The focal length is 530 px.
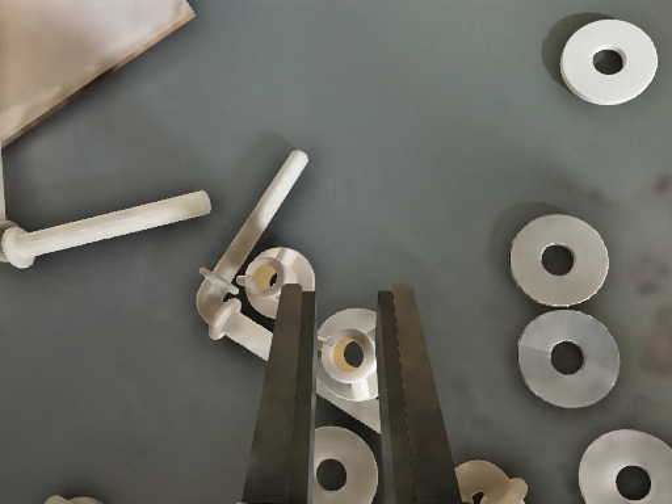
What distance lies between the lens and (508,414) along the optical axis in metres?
0.162

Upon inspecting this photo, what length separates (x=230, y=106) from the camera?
195mm

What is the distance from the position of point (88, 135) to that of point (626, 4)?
7.72 inches

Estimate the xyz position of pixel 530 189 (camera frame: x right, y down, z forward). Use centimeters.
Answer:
(6.3, -2.0, 17.2)

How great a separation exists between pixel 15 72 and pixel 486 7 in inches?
7.10

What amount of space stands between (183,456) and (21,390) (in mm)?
65

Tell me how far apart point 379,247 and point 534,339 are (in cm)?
5.6

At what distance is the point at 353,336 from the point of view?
12.4 centimetres

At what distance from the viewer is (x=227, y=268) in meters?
0.174

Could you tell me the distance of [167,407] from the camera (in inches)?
7.09

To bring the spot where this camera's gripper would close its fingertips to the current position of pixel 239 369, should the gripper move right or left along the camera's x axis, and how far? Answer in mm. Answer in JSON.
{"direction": "left", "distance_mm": 35}

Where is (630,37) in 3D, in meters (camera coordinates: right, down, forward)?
(0.095, -0.069, 0.172)

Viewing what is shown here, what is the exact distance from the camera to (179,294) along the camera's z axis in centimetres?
18.6

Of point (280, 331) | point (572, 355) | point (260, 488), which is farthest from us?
point (572, 355)

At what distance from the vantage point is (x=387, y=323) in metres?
0.108

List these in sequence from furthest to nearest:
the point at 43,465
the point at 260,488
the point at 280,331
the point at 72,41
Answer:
the point at 72,41
the point at 43,465
the point at 280,331
the point at 260,488

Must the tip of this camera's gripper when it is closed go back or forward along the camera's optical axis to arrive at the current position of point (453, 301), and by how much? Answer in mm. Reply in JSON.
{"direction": "forward", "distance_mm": 49}

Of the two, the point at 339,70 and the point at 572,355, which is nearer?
the point at 572,355

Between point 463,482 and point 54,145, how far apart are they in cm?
18.7

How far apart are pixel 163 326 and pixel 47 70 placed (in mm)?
111

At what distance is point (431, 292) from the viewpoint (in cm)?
17.2

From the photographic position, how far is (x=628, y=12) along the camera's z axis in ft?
0.581

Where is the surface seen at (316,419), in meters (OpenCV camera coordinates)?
(-0.006, 0.054, 0.171)

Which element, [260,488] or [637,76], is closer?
[260,488]

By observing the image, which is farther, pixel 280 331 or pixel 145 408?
pixel 145 408

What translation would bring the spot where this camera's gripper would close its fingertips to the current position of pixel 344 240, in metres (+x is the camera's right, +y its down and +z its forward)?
(0.000, -0.018, 0.058)

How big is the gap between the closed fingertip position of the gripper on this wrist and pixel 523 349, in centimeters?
6.9
